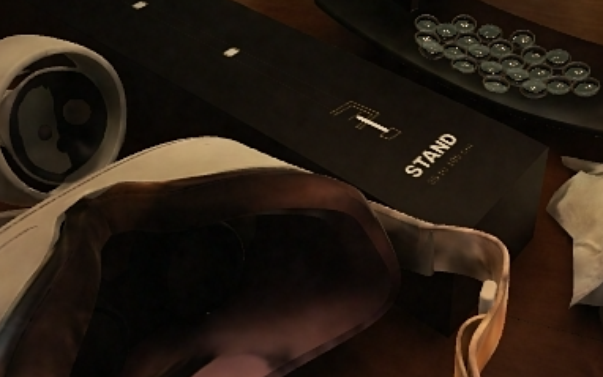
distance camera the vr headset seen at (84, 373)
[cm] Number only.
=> 32.7
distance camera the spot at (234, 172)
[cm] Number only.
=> 32.3
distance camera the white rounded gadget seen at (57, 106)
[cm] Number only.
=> 46.1
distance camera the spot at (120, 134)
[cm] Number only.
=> 45.8
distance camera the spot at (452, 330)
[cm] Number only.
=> 36.6
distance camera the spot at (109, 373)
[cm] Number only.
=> 33.8
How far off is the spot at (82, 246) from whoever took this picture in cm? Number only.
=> 29.9
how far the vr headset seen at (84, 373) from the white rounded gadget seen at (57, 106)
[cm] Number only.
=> 18.9
